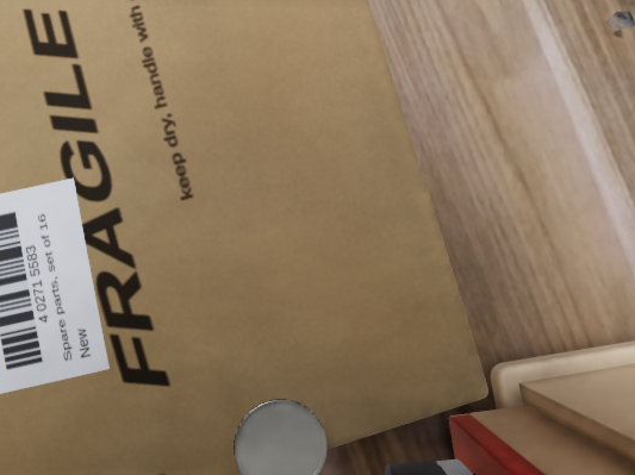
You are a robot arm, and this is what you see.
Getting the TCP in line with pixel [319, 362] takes 1.1cm right and 2.4cm up.
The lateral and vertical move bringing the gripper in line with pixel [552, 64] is 14.0cm right and 14.9cm up.
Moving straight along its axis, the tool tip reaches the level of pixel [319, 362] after 1.8cm.
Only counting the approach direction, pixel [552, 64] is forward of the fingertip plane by 10.5cm.
